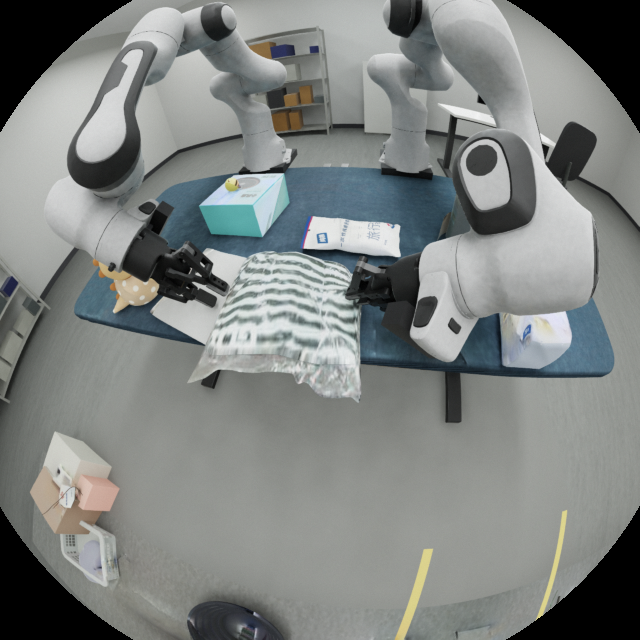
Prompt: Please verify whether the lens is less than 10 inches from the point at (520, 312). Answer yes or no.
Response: yes

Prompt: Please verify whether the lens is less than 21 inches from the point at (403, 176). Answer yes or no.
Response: no

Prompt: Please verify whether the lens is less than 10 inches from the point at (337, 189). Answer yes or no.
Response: no

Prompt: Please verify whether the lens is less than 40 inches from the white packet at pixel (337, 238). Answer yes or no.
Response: yes

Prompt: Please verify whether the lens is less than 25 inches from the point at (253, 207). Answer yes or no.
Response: yes

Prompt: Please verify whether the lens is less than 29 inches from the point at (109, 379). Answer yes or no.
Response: no

